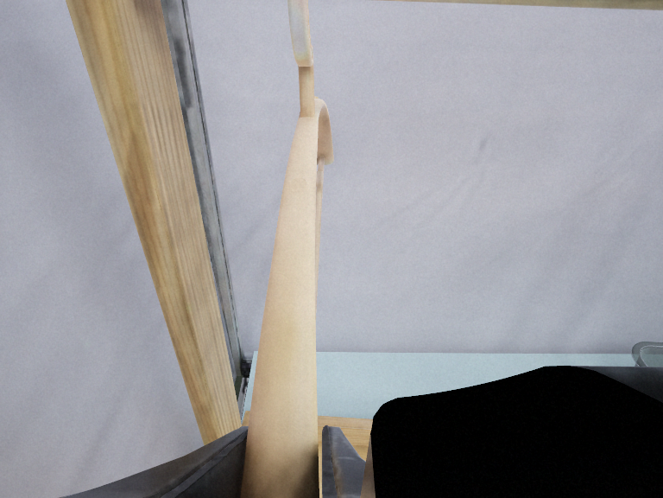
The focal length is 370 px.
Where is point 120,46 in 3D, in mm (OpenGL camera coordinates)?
(-83, 80, -146)

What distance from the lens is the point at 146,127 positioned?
16.7 cm

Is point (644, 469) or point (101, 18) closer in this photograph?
point (644, 469)

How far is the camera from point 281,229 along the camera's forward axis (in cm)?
12.6

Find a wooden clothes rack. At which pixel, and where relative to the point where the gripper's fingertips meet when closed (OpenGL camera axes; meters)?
(165, 230), offset (-0.074, 0.062, -0.081)

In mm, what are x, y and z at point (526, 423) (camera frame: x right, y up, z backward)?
(9, -8, -18)

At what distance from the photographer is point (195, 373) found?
0.26 m

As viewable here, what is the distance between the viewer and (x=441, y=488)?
0.89 inches

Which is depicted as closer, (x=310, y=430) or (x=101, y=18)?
(x=310, y=430)

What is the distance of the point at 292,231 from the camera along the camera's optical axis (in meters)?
0.12

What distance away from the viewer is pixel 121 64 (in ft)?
0.49

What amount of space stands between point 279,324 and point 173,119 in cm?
14.2

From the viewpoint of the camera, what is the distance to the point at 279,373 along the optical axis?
100 mm

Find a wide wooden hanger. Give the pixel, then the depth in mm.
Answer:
[283,354], 102 mm

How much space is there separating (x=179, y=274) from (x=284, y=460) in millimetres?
145

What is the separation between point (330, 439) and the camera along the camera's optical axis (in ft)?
0.31

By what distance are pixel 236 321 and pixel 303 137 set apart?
1.634ft

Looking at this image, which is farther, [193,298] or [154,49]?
[193,298]

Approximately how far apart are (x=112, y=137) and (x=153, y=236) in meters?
0.05
